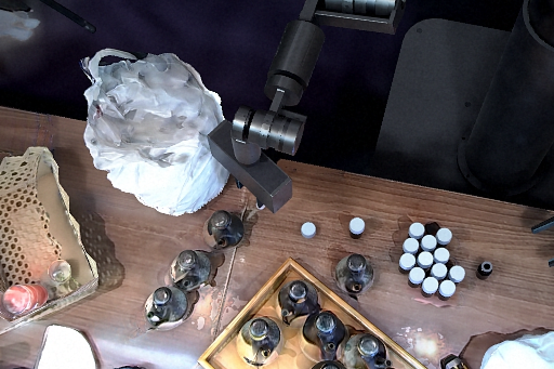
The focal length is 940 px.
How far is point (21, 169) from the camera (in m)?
1.79
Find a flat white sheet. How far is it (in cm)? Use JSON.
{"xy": [62, 351], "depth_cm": 170.6}
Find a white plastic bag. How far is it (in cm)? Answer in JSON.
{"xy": [170, 129], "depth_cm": 170.2}
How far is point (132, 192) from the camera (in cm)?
164.7
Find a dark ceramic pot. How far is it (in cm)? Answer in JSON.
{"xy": [251, 340], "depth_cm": 163.1}
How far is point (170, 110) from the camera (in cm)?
167.4
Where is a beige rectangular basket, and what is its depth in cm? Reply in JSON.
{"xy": [37, 209], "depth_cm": 180.8}
